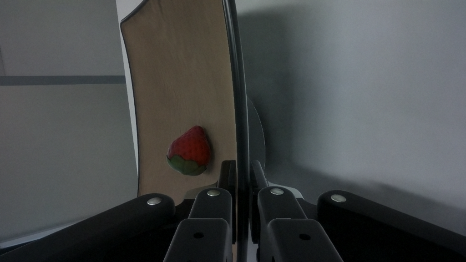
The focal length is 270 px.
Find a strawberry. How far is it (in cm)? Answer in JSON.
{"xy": [188, 158], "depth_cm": 18.7}
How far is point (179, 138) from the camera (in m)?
0.196
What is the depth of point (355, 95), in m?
0.121
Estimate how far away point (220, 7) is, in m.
0.095
